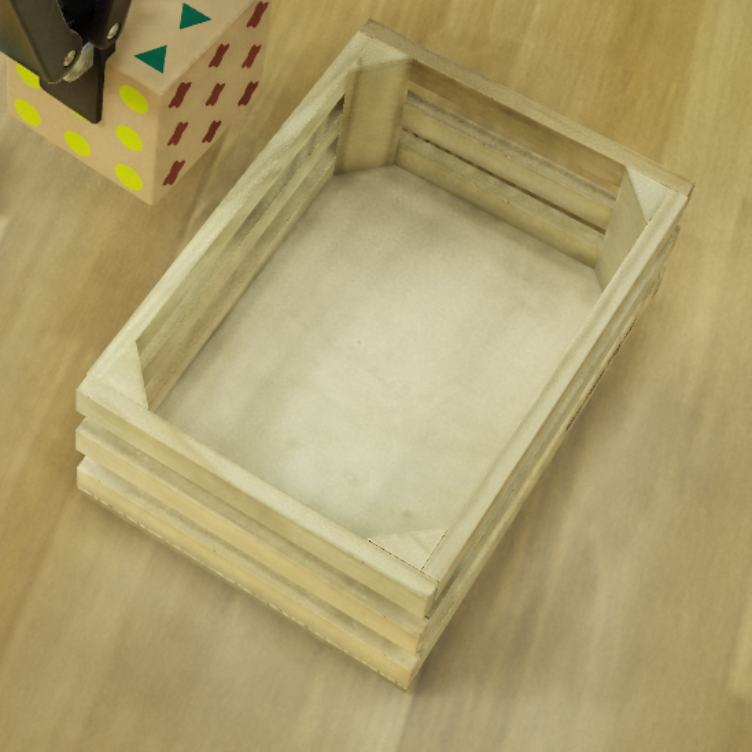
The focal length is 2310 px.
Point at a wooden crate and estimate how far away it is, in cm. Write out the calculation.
Position in the image: (371, 265)
Edge pixels: (218, 577), (520, 94)
Apparent span = sqrt((520 - 218)**2 + (577 - 94)**2) = 570 px
Physical span ~ 16.9 cm
Depth = focal length * physical span / apparent span = 2310 * 16.9 / 570 = 68.5 cm
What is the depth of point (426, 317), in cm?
70.9
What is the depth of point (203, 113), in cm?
64.9
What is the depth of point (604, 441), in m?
0.69
